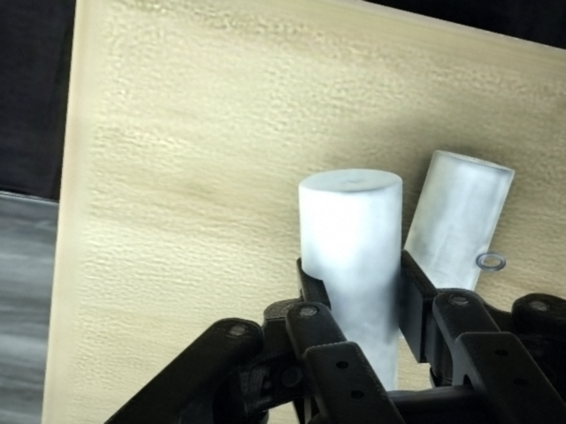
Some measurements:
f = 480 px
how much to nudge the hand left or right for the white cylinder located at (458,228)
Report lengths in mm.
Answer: right 46
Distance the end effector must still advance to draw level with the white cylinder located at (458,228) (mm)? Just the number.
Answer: 18
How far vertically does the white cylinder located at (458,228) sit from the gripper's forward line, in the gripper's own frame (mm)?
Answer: up 11
